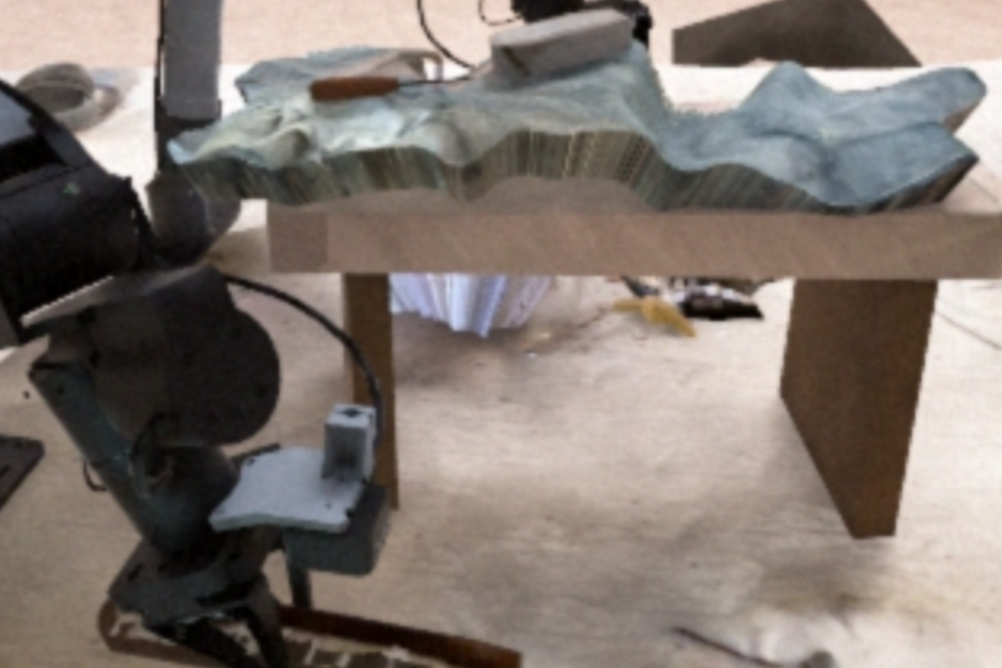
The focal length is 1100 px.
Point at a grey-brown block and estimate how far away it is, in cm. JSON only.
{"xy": [579, 43], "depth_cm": 69.3}
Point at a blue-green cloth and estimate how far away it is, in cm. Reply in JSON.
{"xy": [438, 133], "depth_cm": 62.3}
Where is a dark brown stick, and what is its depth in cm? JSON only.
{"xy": [345, 656], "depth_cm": 55.2}
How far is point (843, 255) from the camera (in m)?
0.636
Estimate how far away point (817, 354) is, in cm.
78.7
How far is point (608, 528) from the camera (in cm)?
75.2
